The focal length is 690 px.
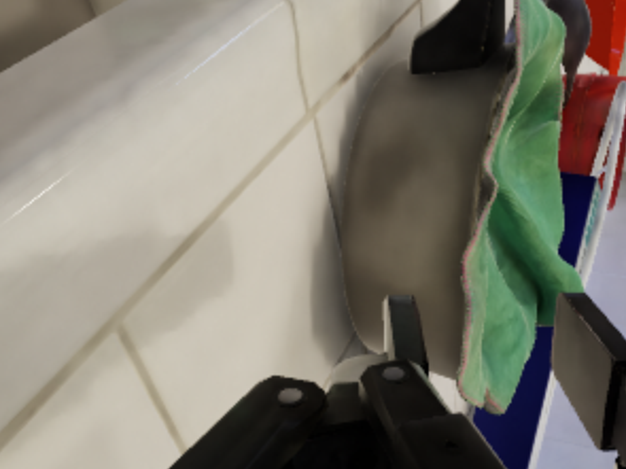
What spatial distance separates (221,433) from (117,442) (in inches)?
3.35

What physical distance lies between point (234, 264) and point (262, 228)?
1.8cm

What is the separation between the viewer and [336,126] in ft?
0.885

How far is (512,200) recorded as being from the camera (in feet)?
1.106

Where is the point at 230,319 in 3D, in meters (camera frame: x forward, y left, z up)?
(0.220, 0.025, -0.027)

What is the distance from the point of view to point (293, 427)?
10.9 cm

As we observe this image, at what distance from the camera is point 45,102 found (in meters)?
0.180

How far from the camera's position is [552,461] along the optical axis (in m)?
0.769

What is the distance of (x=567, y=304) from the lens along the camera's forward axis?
0.154 meters

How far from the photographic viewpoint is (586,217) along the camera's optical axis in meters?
0.507

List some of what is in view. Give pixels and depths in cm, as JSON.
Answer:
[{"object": "green cloth", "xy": [499, 281], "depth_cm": 31.7}]

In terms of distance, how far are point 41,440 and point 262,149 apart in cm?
10.8

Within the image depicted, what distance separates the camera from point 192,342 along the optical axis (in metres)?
0.204

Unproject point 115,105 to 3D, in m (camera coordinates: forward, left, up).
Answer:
(0.174, 0.045, 0.029)
